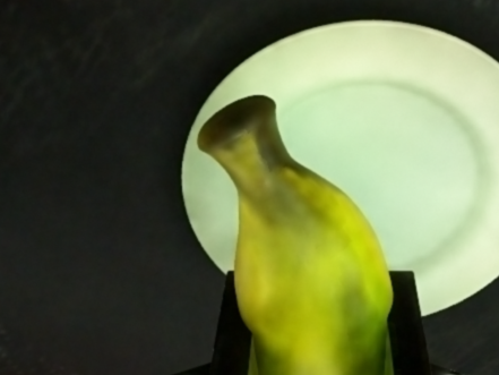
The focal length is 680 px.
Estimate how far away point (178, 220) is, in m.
0.20
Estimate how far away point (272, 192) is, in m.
0.11
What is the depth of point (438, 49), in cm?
15.6
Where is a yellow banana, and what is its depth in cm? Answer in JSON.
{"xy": [290, 233], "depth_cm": 11.4}
